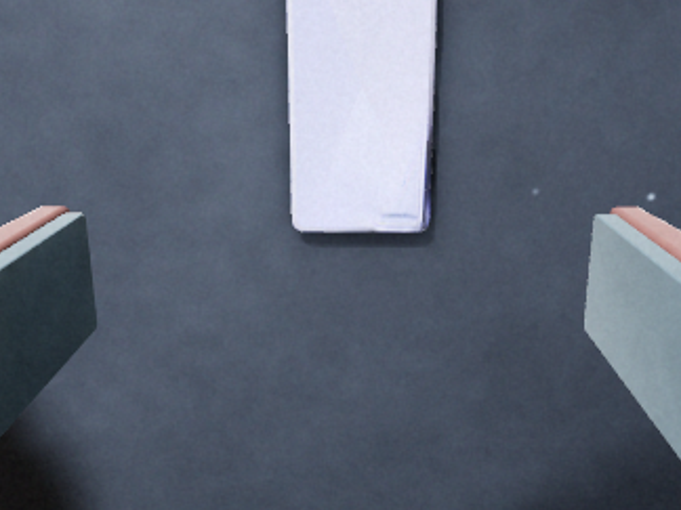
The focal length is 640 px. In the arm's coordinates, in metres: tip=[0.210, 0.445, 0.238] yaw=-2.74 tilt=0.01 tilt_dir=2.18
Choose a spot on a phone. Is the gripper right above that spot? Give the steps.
Phone: at (356, 3)
Spot straight below the gripper: (354, 101)
Offset right in the picture ≈ 0.001 m
Offset up in the picture ≈ 0.048 m
Picture right, in the arm's axes = (cos(yaw), sin(yaw)) = (cos(-2.74), sin(-2.74)) = (-0.920, -0.391)
Picture up, in the arm's axes = (-sin(yaw), cos(yaw)) = (0.391, -0.920)
Move = offset right * picture right + offset up * picture up = 0.001 * (-0.920, -0.391) + 0.048 * (0.391, -0.920) = (0.018, -0.045) m
Target = tip + move = (0.210, 0.445) + (0.018, -0.045) = (0.228, 0.400) m
Distance to move = sqrt(0.018^2 + (-0.045)^2) = 0.048 m
Lined up (within 0.02 m)? 0.048 >= 0.02, so no
